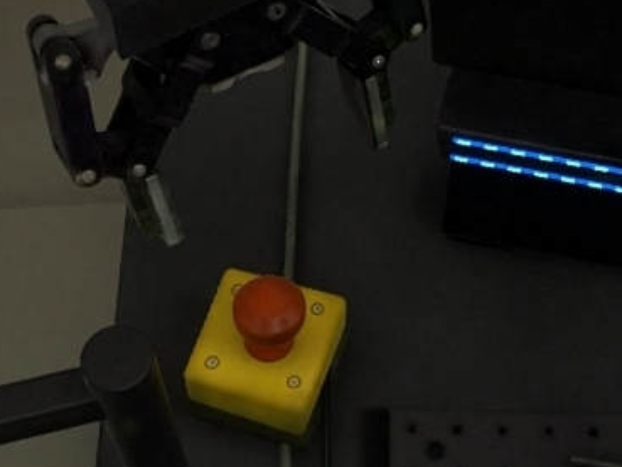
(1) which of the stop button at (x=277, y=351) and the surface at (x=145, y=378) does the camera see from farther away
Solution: stop button at (x=277, y=351)
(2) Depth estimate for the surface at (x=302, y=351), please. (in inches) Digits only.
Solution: 26.9
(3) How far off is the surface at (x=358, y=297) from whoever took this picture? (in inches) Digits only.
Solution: 29.8
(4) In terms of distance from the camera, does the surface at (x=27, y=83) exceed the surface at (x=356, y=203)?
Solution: Yes.
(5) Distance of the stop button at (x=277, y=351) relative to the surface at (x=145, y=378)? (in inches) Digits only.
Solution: 5.8
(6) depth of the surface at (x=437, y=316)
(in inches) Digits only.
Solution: 29.5
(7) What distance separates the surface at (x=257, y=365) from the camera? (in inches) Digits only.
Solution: 26.7
